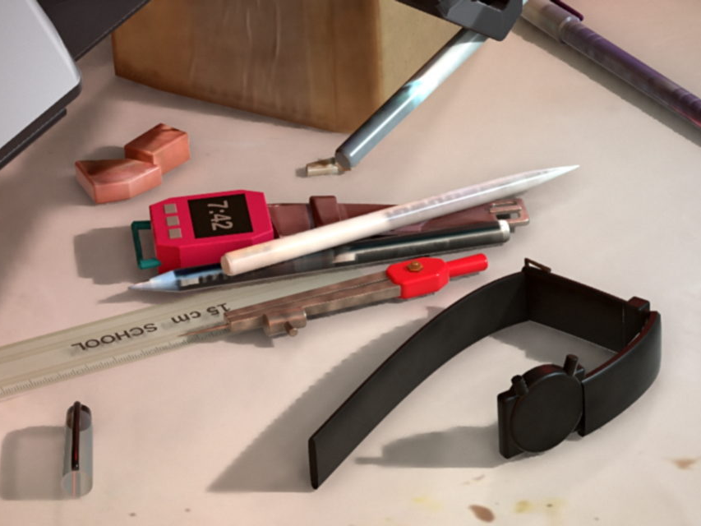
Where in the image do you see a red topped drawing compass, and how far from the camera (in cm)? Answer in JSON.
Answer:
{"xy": [273, 320], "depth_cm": 116.9}

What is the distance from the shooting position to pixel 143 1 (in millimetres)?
967

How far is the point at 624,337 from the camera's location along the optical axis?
1146mm

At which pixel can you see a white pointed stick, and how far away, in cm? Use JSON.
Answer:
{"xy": [398, 218], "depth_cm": 121.5}

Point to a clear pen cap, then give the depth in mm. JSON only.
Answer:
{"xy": [82, 425], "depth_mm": 1118}

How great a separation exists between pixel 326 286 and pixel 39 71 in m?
0.333

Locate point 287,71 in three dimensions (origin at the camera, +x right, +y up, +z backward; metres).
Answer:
(-0.024, 0.073, -1.299)

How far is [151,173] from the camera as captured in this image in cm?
126.6

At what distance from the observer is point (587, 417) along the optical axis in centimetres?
110.8

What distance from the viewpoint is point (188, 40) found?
131.8 centimetres

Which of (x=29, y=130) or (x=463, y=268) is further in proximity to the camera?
(x=463, y=268)

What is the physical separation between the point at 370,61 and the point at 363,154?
15.0 cm

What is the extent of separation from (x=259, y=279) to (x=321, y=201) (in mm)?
44

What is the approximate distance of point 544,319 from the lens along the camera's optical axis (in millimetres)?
1169

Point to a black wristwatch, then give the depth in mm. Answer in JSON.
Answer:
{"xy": [637, 332], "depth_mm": 1141}

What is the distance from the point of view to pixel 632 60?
51.84 inches

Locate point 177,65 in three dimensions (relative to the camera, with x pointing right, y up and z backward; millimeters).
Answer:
(-68, 77, -1327)

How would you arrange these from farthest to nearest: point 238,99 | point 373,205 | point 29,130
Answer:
1. point 238,99
2. point 373,205
3. point 29,130

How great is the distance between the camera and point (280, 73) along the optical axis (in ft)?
4.269

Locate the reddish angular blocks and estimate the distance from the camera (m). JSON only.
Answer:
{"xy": [164, 146], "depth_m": 1.273}

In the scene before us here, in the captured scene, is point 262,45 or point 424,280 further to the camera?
point 262,45

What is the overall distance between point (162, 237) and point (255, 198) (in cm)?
4.1
